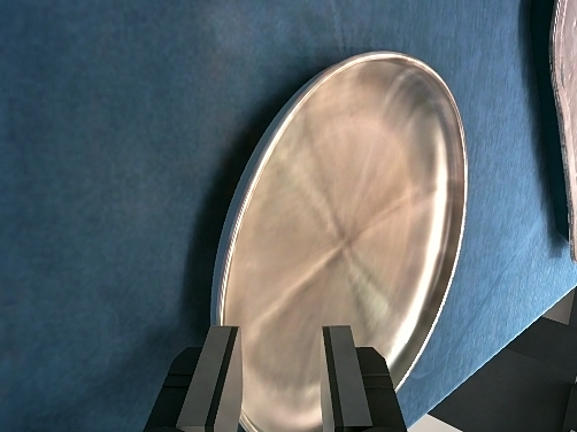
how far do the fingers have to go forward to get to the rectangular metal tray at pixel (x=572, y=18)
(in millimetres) around 241 millimetres
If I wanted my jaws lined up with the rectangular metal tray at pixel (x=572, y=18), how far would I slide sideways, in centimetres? right 17.1 centimetres
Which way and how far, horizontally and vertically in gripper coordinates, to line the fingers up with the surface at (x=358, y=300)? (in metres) right 0.027 metres, down 0.022 metres
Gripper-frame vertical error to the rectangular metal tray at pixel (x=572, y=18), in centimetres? up 8.4 centimetres
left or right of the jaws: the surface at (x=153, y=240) left
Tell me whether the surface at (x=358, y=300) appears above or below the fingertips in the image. above
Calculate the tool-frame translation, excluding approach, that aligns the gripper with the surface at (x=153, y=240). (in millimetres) left 31 millimetres, up 27 millimetres
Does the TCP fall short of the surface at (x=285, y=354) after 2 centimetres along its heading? yes
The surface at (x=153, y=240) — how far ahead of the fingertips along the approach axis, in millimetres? around 16 millimetres
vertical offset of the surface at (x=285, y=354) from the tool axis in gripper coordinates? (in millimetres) down 26 millimetres
